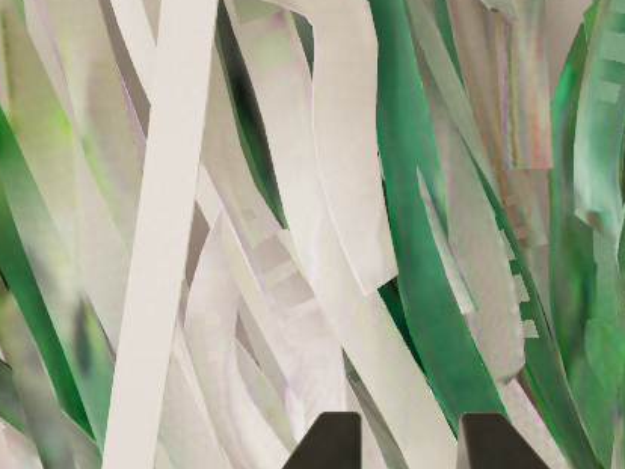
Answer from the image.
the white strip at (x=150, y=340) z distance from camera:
17 centimeters.
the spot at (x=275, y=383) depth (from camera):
20 centimeters.
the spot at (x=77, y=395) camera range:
21 centimeters.
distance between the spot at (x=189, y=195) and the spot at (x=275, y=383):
5 centimeters.
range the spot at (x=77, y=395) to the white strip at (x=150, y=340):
4 centimeters.
